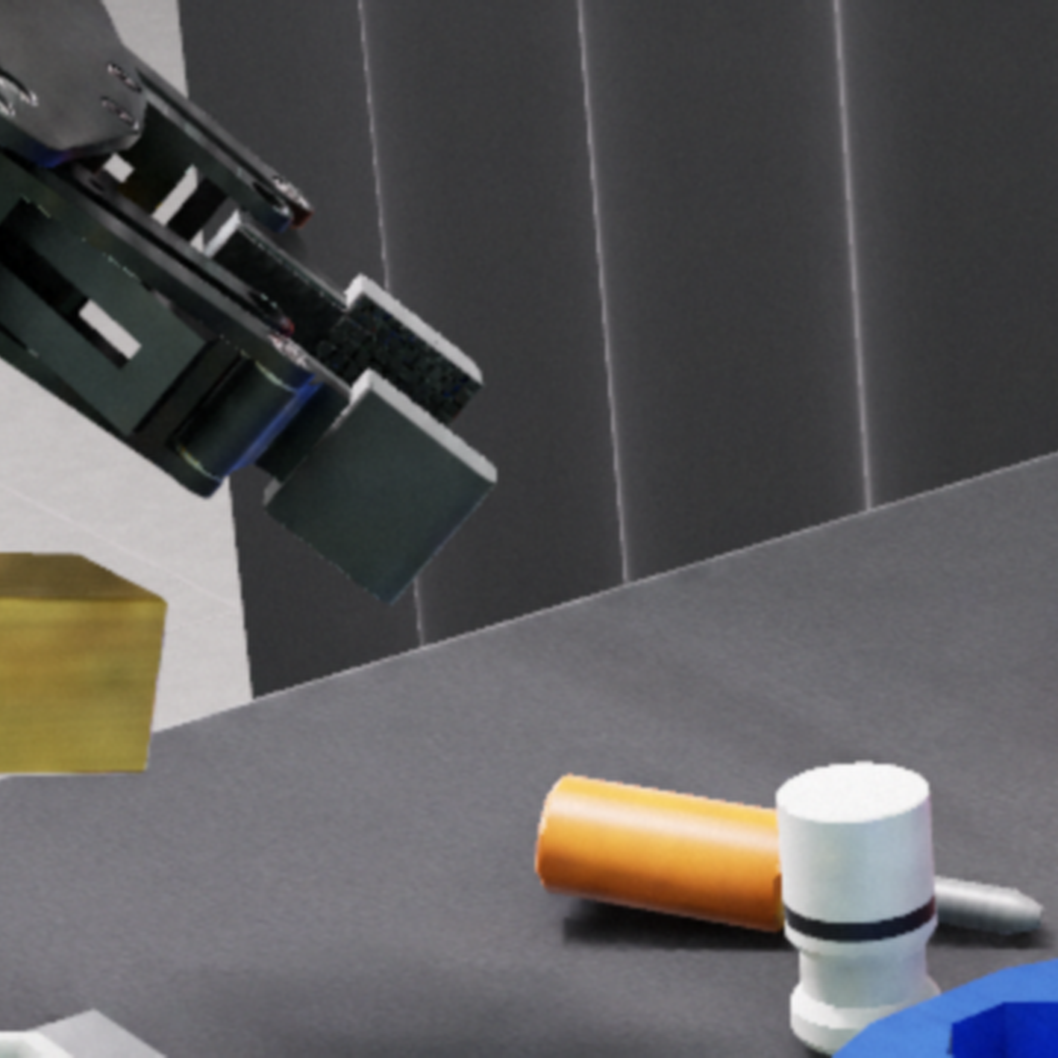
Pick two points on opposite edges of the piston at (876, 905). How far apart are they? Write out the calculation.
True size ≈ 1.8 cm
Endpoints: (784, 912), (934, 902)
Apparent size = sqrt((934 - 784)^2 + (912 - 902)^2) = 150 px
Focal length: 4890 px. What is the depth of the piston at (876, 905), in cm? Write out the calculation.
Distance = focal length * true size / apparent size = 4890 * 1.8 / 150 = 58.7 cm
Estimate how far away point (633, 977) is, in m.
0.607
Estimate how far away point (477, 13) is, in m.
2.257
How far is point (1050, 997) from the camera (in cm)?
53.3
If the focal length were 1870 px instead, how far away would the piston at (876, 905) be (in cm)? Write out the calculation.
Distance = focal length * true size / apparent size = 1870 * 1.8 / 150 = 22.4 cm
